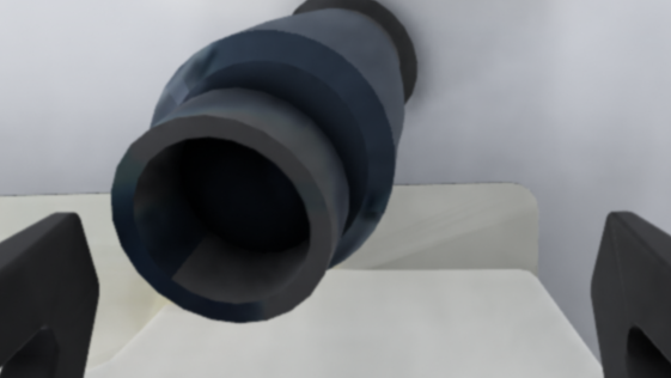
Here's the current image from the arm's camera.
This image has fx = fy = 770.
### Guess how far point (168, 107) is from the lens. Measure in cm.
Somewhere near 11.2 centimetres.

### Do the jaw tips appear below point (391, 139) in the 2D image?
Yes.

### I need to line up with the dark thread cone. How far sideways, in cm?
My estimate is 1.1 centimetres to the left.

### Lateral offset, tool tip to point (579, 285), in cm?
Estimate: 8.6 centimetres to the right.

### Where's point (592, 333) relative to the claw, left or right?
Right!

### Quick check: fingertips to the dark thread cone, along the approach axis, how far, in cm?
0.9 centimetres more.

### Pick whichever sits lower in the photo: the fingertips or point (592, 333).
In the photo, point (592, 333) appears lower than the fingertips.

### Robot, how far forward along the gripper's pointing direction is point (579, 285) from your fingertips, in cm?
14.2 centimetres.

